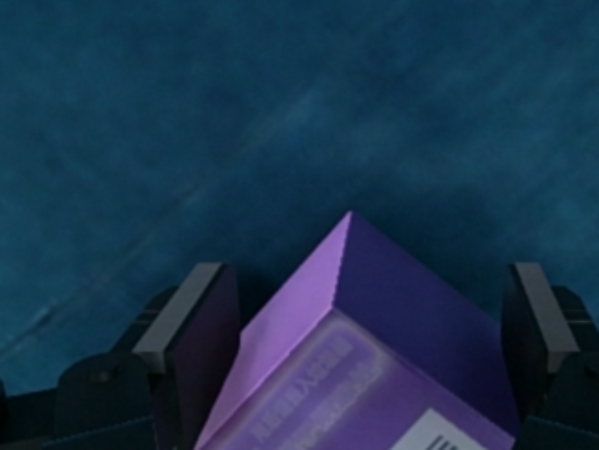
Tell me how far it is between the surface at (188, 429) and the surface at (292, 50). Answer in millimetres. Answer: 76
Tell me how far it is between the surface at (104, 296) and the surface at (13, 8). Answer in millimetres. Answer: 67
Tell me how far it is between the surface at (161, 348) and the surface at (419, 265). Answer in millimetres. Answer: 63
